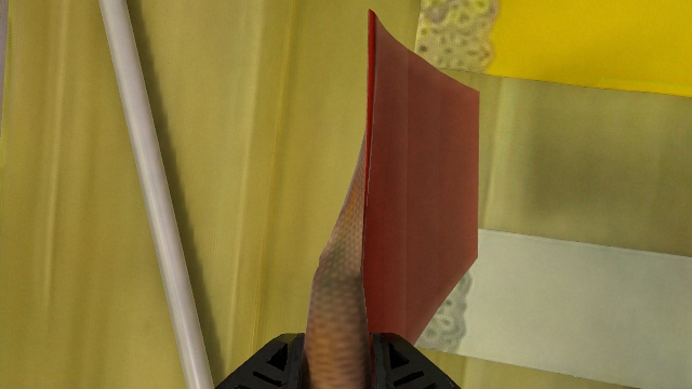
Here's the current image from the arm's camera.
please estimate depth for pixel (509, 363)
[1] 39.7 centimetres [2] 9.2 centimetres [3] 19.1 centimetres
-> 1
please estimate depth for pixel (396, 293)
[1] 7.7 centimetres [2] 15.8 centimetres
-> 2
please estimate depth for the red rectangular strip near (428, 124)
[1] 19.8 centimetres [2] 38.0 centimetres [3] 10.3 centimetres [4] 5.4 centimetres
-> 1
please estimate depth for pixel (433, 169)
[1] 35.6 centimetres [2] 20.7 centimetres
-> 2
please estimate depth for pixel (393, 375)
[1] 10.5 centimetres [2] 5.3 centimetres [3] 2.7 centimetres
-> 1
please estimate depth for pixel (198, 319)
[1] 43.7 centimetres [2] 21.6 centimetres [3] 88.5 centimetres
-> 1
